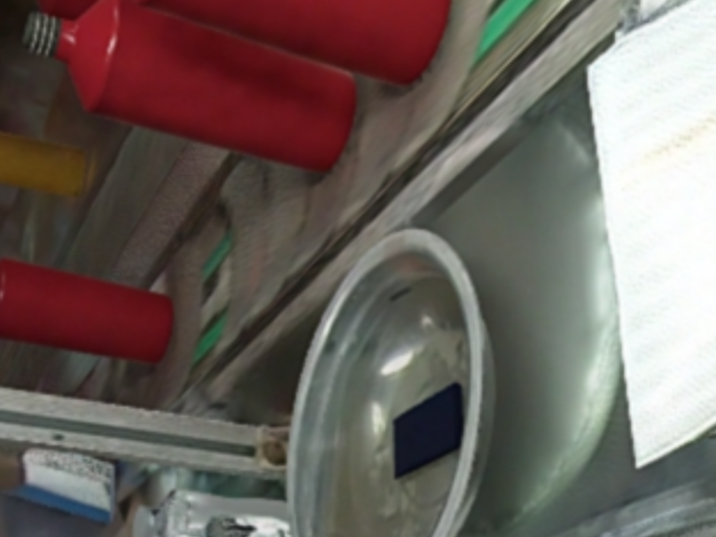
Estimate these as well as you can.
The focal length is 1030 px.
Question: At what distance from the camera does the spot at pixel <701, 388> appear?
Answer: 325 mm.

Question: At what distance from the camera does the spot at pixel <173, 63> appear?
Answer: 659 mm.

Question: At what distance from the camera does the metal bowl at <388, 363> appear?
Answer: 603 mm.

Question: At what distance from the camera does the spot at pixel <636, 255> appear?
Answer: 364 mm.

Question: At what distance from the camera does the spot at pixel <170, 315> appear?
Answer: 1021 mm.

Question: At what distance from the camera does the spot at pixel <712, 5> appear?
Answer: 378 mm.

